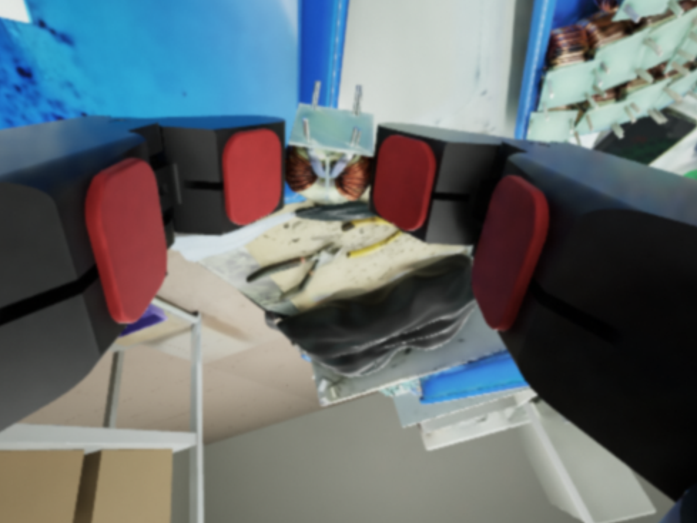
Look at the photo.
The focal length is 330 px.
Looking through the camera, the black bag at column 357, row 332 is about 44.4cm away.
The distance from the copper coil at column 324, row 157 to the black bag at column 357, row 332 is 33.0cm.
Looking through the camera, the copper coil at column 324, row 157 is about 14.3cm away.
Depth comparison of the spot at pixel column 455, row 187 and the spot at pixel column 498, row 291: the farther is the spot at pixel column 455, row 187.
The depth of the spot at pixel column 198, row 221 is 11.5cm.
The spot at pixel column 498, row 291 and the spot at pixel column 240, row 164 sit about 8.8cm from each other.
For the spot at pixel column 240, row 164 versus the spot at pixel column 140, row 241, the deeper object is the spot at pixel column 240, row 164.
